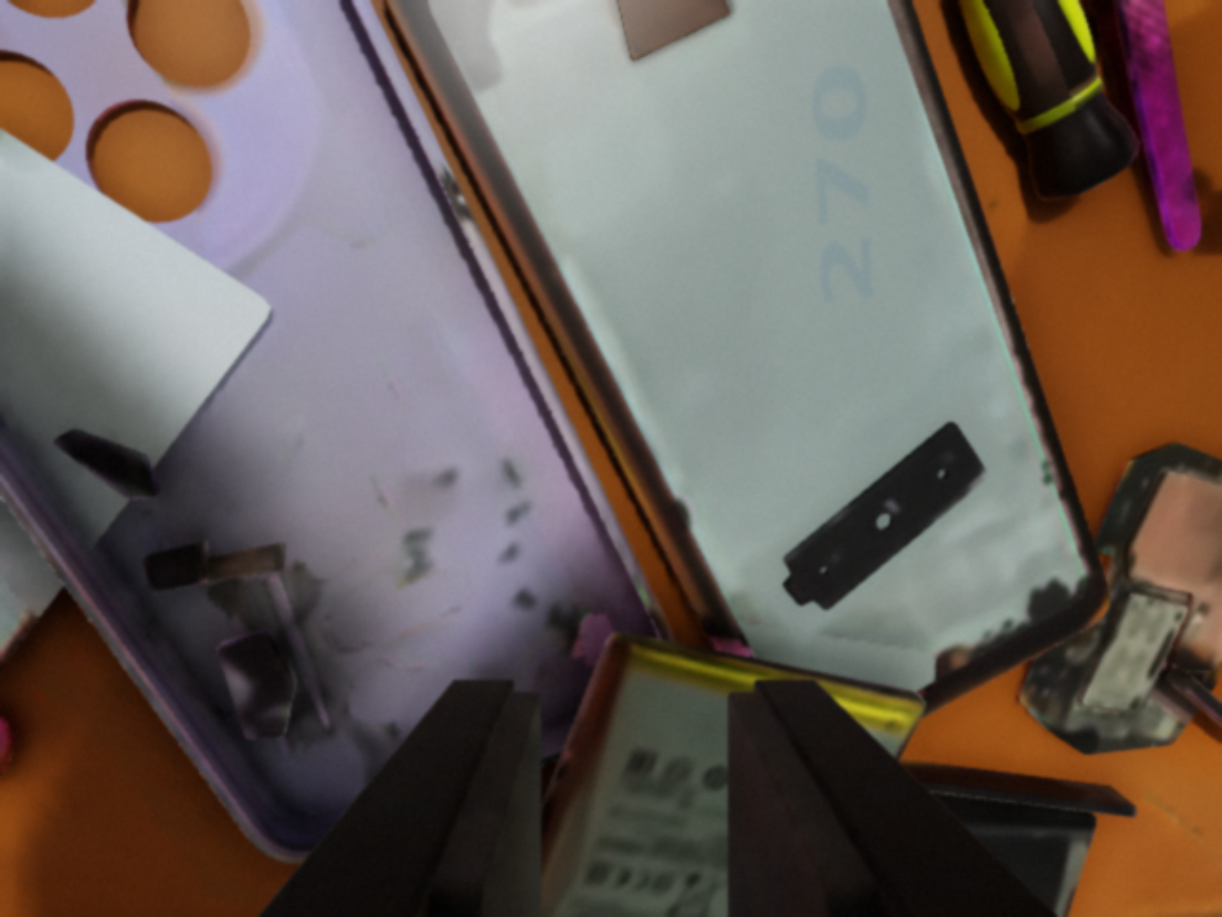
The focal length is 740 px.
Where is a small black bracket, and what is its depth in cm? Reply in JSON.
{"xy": [898, 491], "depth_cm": 14.5}
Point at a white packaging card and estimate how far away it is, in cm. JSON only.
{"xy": [98, 276], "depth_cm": 11.9}
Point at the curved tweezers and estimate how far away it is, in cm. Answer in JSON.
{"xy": [1156, 96], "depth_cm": 14.1}
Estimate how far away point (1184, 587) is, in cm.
16.8
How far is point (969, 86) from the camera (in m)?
0.139
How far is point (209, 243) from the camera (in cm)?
12.2
